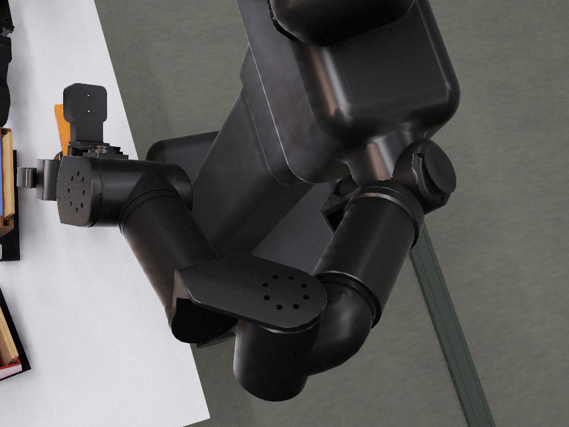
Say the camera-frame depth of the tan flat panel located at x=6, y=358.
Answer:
1.15 m
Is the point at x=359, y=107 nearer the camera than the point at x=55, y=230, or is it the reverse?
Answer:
the point at x=359, y=107
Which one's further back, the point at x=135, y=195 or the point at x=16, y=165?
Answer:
the point at x=16, y=165
